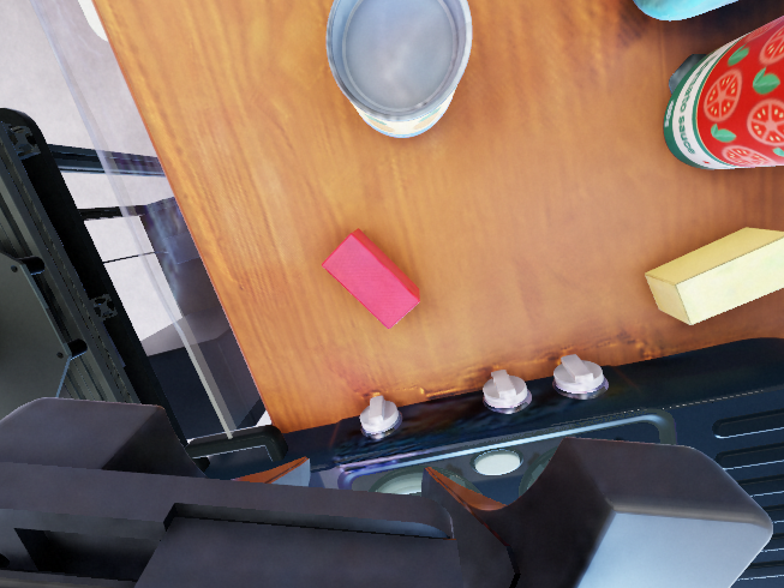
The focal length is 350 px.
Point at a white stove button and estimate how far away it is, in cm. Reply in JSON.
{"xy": [490, 461], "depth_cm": 23.3}
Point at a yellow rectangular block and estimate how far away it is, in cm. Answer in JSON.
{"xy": [752, 257], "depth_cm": 19.5}
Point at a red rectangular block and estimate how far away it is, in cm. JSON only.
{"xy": [388, 292], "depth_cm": 22.3}
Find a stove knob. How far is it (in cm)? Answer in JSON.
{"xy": [371, 420], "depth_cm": 25.0}
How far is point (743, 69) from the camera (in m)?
0.155
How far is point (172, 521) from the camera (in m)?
0.036
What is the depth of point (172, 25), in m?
0.219
